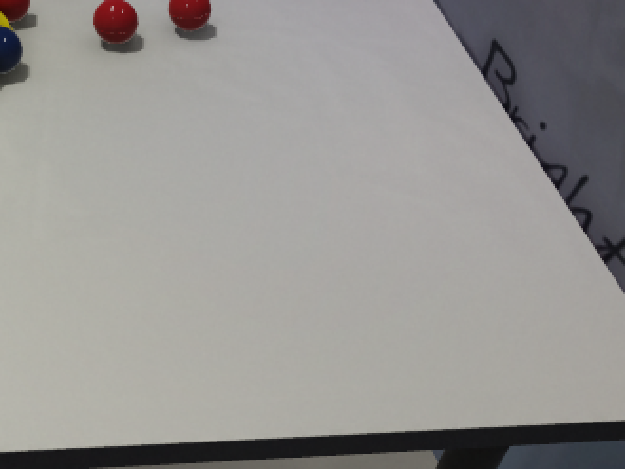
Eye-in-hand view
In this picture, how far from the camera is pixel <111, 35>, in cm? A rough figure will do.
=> 59 centimetres.
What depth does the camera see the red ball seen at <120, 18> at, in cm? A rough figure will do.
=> 58 centimetres.
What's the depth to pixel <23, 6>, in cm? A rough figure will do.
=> 60 centimetres.
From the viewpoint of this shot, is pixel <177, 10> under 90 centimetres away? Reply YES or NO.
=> YES.
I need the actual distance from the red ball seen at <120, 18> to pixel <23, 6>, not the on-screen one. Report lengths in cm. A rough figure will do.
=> 8 centimetres.
